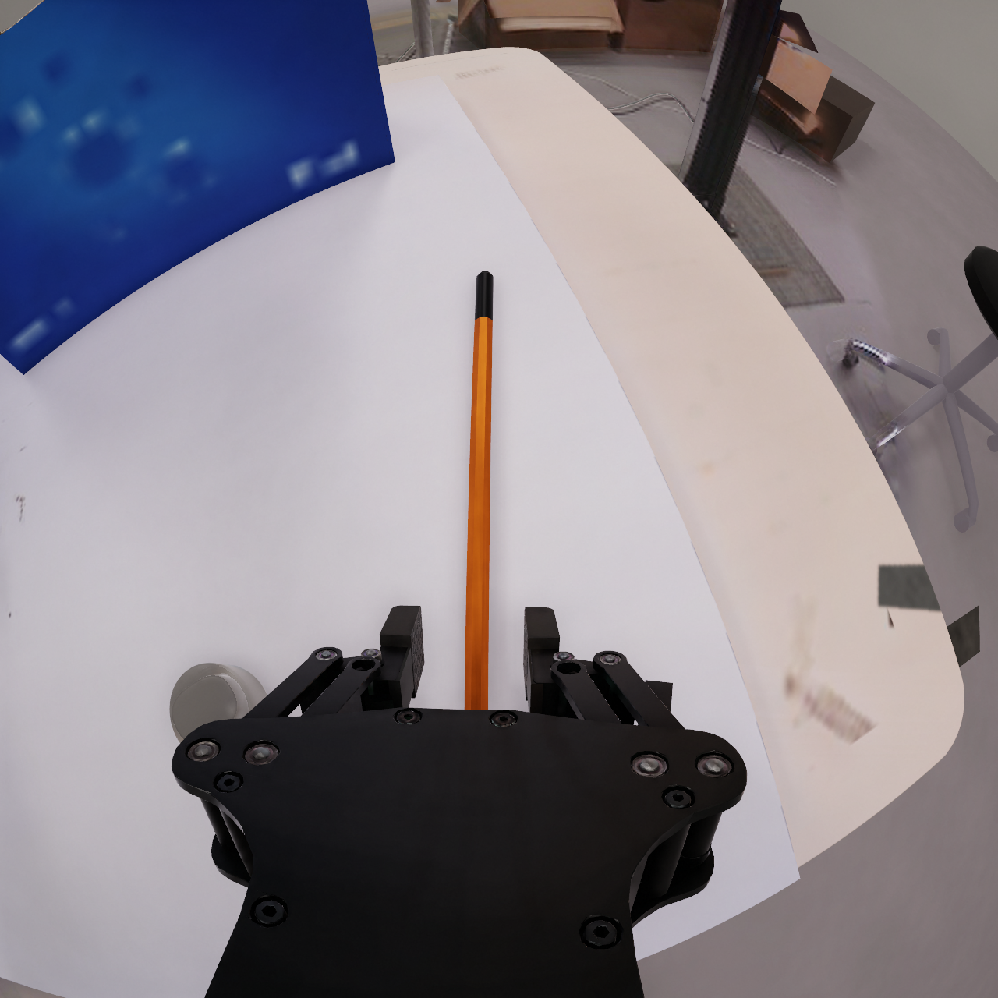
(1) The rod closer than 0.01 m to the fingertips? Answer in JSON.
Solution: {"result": false}
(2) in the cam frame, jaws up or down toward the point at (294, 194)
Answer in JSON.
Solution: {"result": "up"}
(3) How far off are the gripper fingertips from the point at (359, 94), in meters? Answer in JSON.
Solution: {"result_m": 0.253}
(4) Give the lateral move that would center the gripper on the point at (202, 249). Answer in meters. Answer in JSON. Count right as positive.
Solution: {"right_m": -0.151}
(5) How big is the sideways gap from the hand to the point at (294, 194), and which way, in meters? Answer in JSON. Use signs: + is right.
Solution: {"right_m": -0.102}
